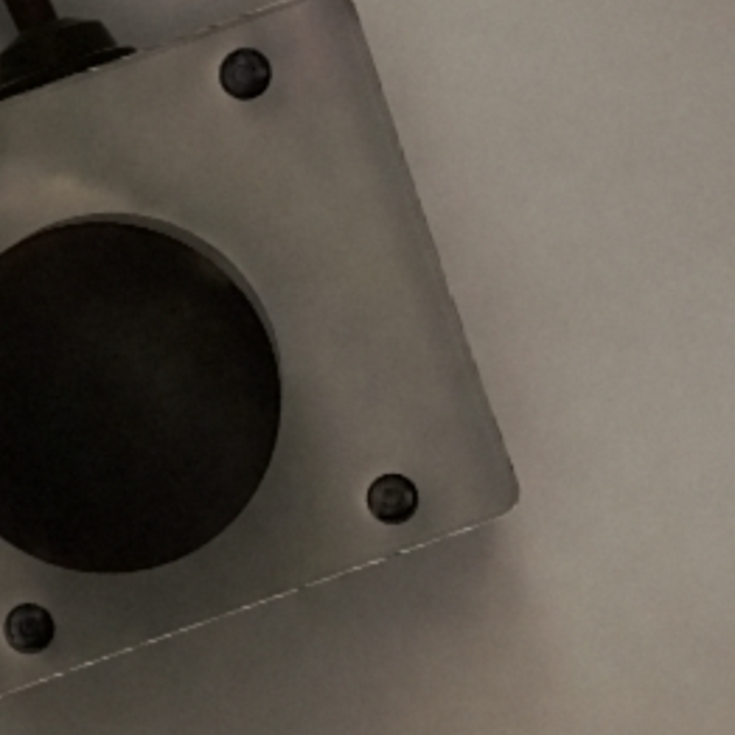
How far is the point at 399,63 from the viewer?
31.0 cm

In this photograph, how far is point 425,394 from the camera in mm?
257

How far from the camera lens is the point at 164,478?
0.21 m

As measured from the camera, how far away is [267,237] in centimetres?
25.4

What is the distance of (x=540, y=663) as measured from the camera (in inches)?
12.54

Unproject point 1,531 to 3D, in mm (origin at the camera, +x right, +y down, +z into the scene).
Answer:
(-38, 17, 211)

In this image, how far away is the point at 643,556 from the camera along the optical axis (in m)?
0.32

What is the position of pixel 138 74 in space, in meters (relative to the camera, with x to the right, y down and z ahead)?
(-0.028, -0.036, 0.251)

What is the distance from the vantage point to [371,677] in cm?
31.7

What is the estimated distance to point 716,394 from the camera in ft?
1.04
